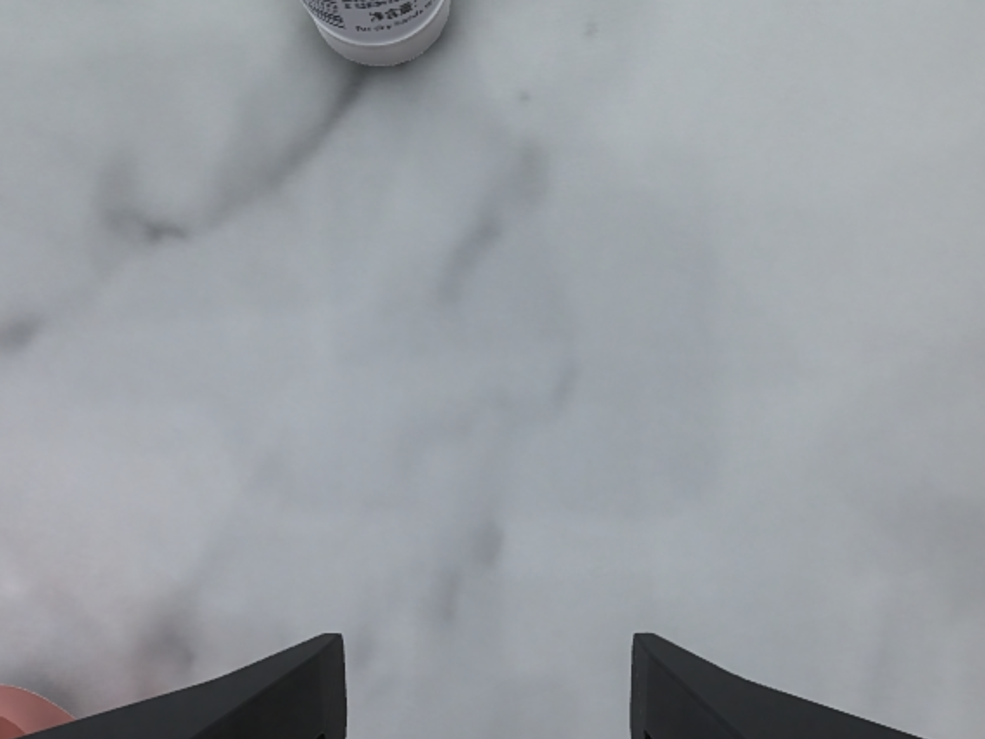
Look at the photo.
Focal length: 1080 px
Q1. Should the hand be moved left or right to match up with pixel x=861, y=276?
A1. Right.

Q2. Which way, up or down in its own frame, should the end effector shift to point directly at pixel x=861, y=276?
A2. Up.

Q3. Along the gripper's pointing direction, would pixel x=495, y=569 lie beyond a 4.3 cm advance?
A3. Yep.

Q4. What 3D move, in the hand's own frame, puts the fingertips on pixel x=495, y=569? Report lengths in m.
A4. Left 0.001 m; down 0.030 m; forward 0.093 m.

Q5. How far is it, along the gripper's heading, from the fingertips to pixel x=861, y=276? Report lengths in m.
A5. Around 0.117 m.

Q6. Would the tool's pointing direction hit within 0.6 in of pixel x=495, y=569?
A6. Nope.

